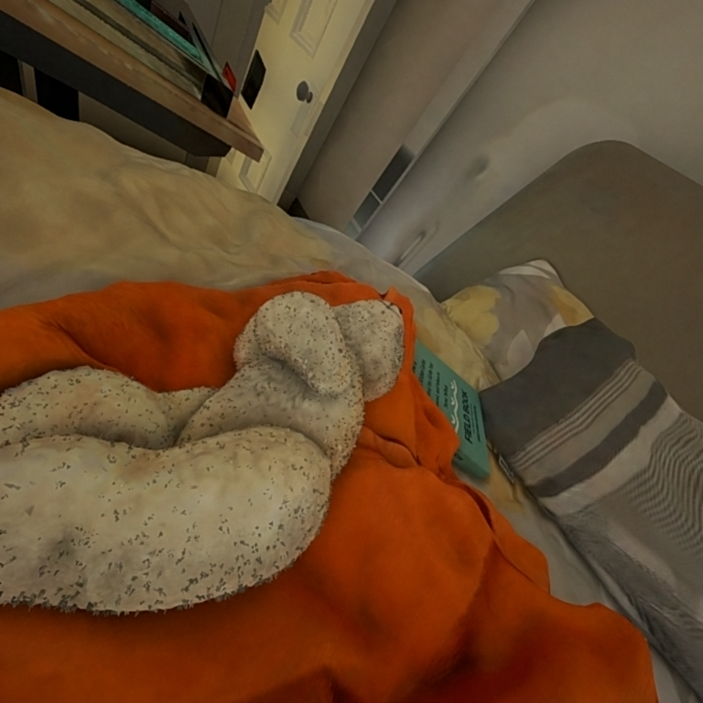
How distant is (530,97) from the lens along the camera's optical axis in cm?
96.6

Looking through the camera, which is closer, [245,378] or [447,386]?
[245,378]

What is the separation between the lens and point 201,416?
0.102 m

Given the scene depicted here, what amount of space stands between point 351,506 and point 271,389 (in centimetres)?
7.4

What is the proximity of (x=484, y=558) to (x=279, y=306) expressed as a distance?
0.188 meters

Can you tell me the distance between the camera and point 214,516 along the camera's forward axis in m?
0.064

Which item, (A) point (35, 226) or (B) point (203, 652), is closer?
(B) point (203, 652)

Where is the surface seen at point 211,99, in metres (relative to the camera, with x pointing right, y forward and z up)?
(-0.227, 0.412, 0.410)

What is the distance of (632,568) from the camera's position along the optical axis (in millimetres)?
324

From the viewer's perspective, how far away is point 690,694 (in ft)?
1.034

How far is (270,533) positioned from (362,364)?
95mm

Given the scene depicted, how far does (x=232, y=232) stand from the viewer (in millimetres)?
302

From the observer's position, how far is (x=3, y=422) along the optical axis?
0.253 ft

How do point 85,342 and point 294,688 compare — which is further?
point 85,342

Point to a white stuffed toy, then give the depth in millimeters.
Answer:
(137,512), 59 millimeters

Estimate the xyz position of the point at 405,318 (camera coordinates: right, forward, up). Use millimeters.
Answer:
(65, 303, 40)

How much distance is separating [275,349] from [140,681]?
105 mm

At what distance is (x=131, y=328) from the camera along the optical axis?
139 millimetres
